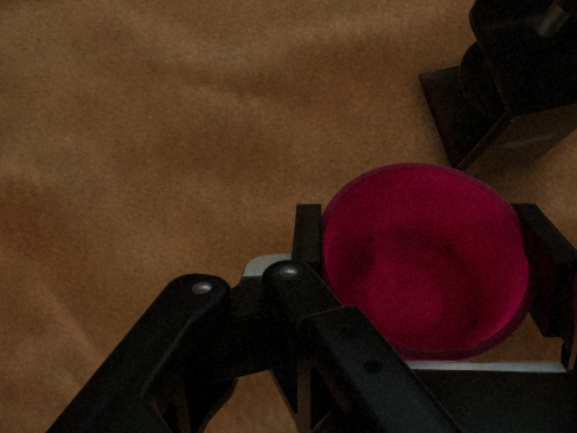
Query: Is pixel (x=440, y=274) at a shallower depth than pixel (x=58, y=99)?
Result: yes
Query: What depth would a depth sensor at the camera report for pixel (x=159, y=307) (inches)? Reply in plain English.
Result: The image puts pixel (x=159, y=307) at a depth of 4.3 inches.
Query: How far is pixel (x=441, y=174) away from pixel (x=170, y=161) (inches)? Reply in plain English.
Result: The distance separating pixel (x=441, y=174) and pixel (x=170, y=161) is roughly 6.1 inches.
